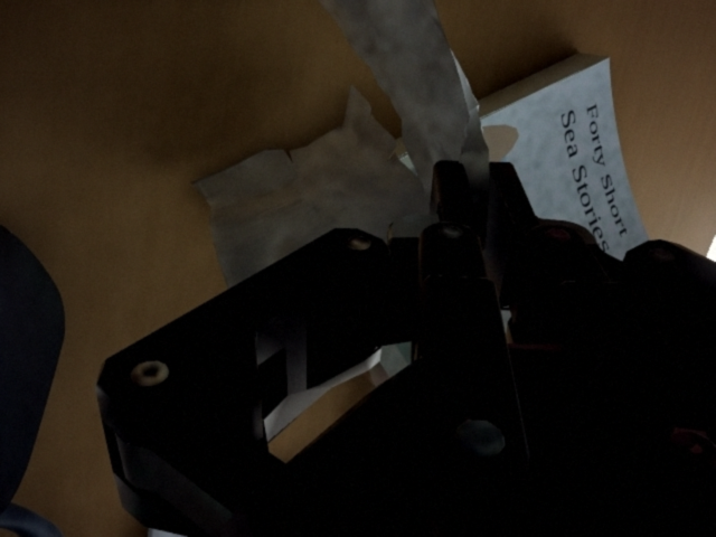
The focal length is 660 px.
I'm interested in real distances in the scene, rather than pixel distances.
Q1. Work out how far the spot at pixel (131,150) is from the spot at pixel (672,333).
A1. ~249 millimeters.

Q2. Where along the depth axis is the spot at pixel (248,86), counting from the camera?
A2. ~318 millimeters.

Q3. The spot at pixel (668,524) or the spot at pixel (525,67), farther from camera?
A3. The spot at pixel (525,67).

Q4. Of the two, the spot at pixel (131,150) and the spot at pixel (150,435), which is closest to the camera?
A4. The spot at pixel (150,435).

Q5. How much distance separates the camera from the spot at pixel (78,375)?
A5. ~332 millimeters.

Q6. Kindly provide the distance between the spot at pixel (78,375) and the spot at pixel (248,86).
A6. ~167 millimeters.

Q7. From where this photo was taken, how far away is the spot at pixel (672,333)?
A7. ~133 millimeters.

